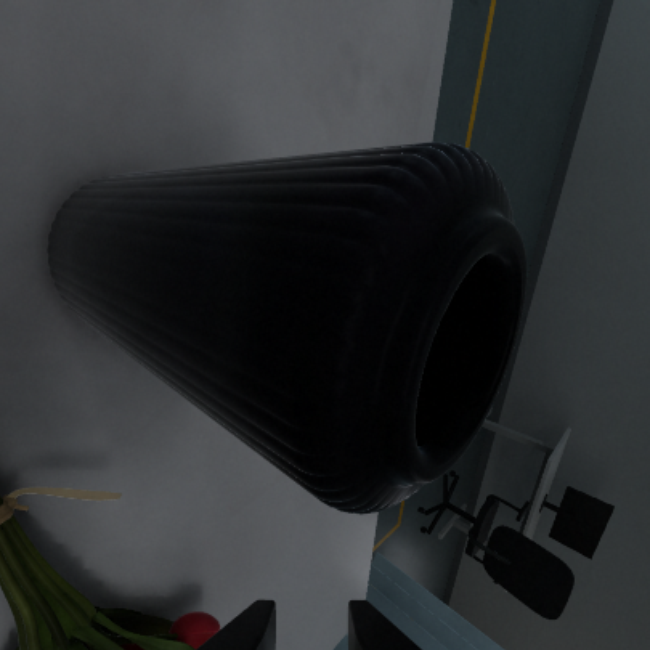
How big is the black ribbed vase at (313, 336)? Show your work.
Physical span ≈ 12.3 cm
Opposite edges: (128, 355), (521, 315)
Span in pixels = √((521 − 128)² + (355 − 315)²) = 395 px
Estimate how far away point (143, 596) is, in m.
0.285
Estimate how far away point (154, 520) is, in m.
0.272
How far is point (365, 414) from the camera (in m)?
0.066
